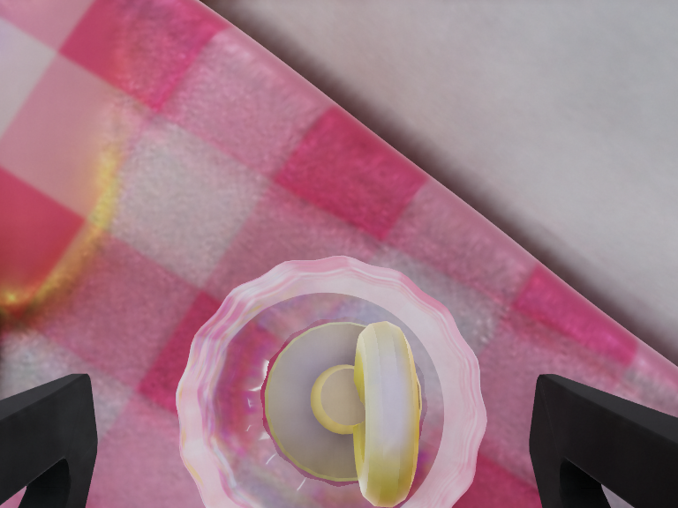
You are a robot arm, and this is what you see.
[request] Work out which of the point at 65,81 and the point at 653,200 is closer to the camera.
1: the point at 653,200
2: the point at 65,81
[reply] 1: the point at 653,200
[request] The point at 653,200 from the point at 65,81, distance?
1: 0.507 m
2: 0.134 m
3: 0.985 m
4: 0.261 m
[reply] 2: 0.134 m
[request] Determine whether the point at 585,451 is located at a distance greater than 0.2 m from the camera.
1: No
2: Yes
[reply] 1: No
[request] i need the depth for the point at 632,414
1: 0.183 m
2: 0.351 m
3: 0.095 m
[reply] 3: 0.095 m
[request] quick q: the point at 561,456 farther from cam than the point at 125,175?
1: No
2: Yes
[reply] 1: No
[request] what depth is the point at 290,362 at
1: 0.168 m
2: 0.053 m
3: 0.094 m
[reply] 3: 0.094 m
